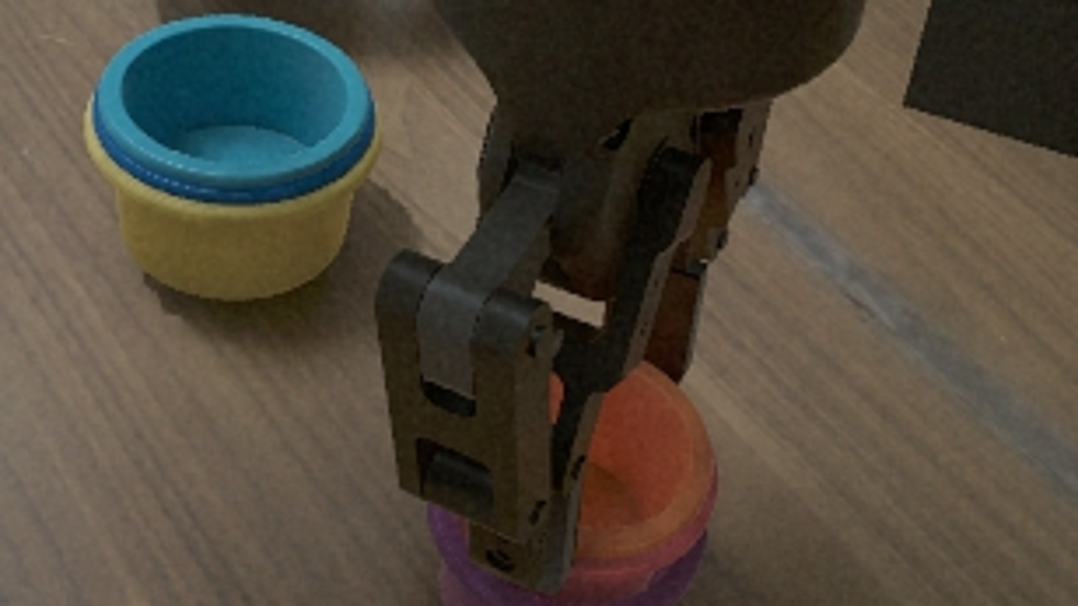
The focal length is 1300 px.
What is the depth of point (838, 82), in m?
0.54
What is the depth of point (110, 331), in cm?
38.1
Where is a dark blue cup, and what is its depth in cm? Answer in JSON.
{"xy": [299, 183], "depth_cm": 36.6}
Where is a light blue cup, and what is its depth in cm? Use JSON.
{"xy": [208, 110], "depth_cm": 42.4}
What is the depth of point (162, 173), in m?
0.36
